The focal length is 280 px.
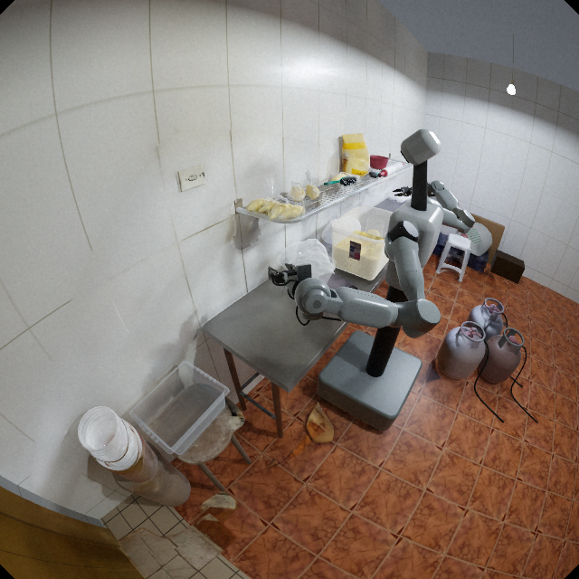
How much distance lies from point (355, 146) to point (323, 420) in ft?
5.958

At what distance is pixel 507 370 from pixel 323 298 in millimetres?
1955

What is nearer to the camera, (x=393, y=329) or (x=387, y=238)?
(x=387, y=238)

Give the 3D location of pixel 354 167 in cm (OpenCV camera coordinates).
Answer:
(42.4, -79.8, 165.1)

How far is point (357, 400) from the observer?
61.55 inches

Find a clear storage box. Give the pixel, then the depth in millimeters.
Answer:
(177, 430), 1048 millimeters

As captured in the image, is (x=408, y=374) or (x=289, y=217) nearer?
(x=289, y=217)

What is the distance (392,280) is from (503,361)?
4.452 feet

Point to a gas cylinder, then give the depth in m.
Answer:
(498, 365), 1.631 m

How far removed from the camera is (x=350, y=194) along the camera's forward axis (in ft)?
4.436

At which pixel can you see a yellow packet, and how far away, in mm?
(351, 156), 1607 mm

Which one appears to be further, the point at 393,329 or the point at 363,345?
the point at 363,345

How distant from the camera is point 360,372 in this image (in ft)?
5.675

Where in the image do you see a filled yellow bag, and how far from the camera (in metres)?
(296,190), 1.045 metres

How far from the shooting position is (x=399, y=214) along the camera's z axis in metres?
1.011

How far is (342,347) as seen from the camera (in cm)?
190.7

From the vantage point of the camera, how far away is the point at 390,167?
1821 millimetres

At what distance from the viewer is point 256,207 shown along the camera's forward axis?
3.684 ft

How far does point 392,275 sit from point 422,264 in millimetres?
182

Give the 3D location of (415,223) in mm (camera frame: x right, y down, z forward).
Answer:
(491, -259, 974)

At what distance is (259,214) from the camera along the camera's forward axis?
1.107 m
